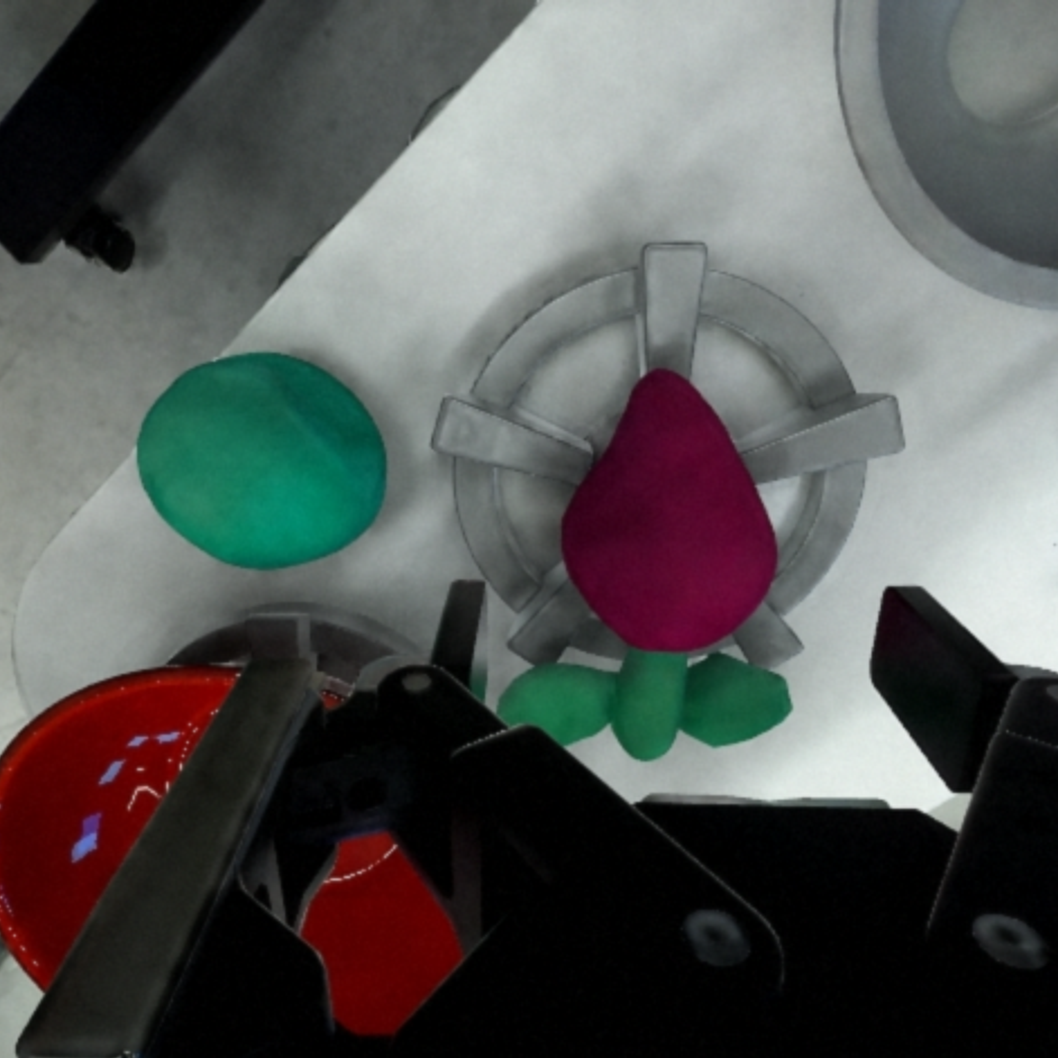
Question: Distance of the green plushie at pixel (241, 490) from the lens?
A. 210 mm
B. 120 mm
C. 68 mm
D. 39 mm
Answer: A

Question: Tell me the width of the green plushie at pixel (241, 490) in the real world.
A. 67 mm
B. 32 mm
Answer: A

